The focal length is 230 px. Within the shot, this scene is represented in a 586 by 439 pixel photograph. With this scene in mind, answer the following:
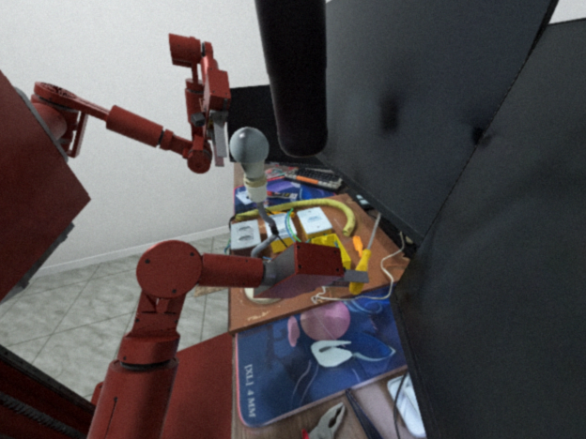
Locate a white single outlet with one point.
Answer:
[309,222]

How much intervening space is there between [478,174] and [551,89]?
0.082 metres

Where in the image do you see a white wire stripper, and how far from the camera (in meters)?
(326, 351), 0.427 meters

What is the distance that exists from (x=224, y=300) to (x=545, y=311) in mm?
1566

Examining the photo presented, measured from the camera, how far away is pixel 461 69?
0.821ft

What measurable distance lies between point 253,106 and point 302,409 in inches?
41.05

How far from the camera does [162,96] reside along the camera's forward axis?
1547mm

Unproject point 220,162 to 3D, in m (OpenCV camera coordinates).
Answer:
(-0.169, -0.135, 0.570)

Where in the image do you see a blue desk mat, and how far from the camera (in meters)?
[295,374], 0.408 meters

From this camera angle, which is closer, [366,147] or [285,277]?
[285,277]

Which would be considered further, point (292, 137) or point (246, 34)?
point (246, 34)

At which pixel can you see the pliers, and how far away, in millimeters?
[318, 435], 331 millimeters

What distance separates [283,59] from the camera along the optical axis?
20.1cm

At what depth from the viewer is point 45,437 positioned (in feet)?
1.907

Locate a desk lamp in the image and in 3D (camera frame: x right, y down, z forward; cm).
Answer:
(253,146), at (-5.8, -11.0, 36.0)

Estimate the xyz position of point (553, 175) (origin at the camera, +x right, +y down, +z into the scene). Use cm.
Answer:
(18.9, -3.1, 15.5)

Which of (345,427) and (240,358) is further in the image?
(240,358)

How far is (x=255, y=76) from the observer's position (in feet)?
5.184

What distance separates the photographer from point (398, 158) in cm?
37.1

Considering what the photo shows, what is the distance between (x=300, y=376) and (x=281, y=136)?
391 millimetres

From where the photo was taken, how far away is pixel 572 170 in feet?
0.471

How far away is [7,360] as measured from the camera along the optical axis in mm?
524
